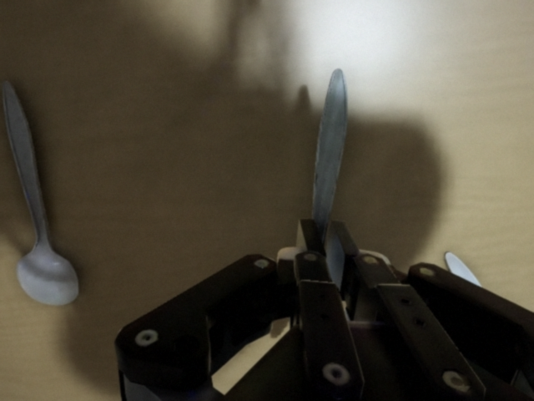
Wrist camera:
Right or left: which way to slide the gripper toward the white plastic spoon near (59, 275)?
Looks like left.
Distance the end effector must still advance to draw even with the white plastic spoon near (59, 275) (centimetres)?
Close to 2.8 centimeters.
If I want the jaws centered on the white plastic spoon near (59, 275) vertically in the wrist view, how far up or down do I go (centimetres)?
Go 3.9 centimeters down.
